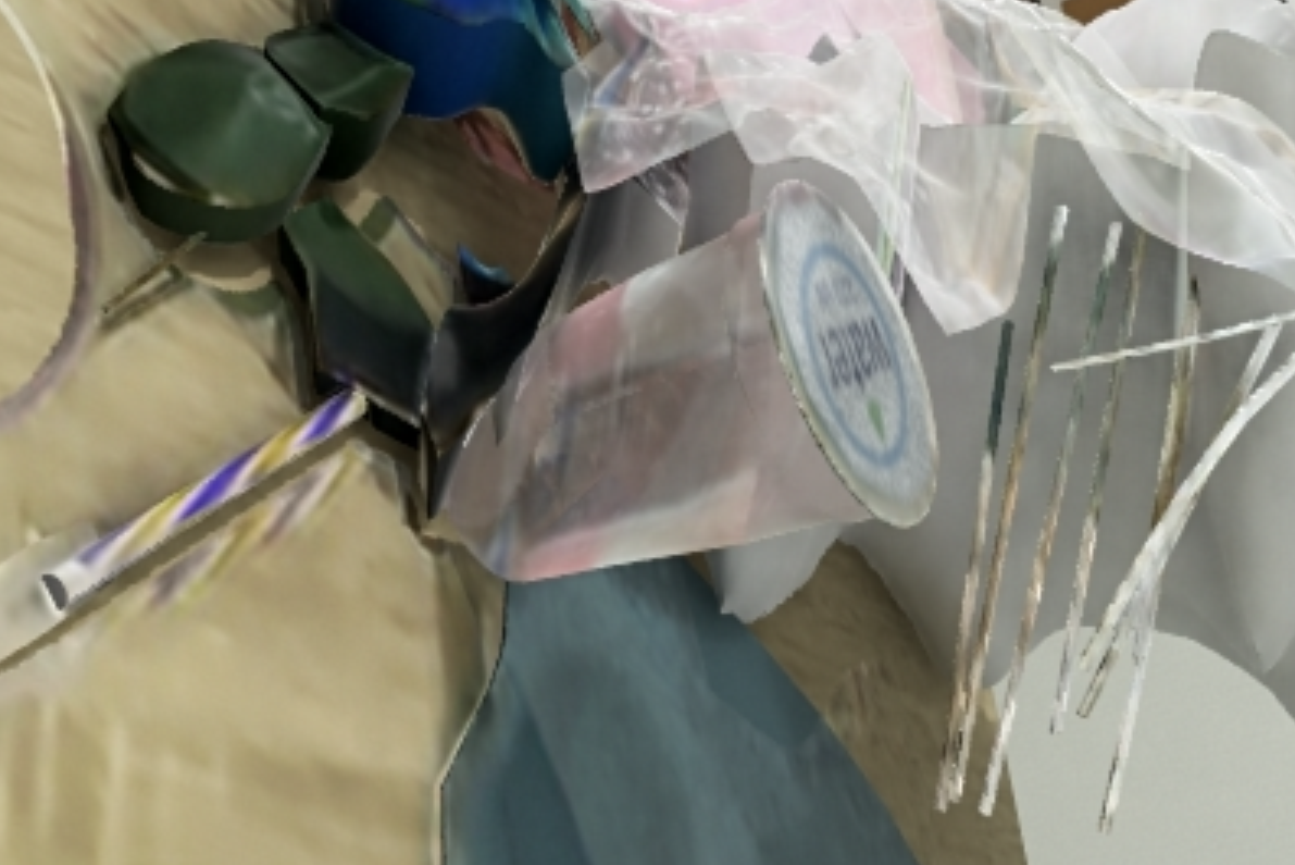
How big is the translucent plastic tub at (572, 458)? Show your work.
Real span ≈ 8.8 cm
Opposite edges: (489, 404), (913, 344)
Apparent span = √((913 − 489)² + (404 − 344)²) = 428 px
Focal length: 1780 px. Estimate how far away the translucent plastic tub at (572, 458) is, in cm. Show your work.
Distance from the camera = focal length × real span ÷ apparent span = 1780 × 8.8 ÷ 428 = 36.6 cm
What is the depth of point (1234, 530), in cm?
40.3
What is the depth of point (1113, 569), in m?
0.475
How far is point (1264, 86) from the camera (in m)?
0.356
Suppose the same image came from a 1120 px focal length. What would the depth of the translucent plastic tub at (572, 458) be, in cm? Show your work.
Distance from the camera = focal length × real span ÷ apparent span = 1120 × 8.8 ÷ 428 = 23.0 cm
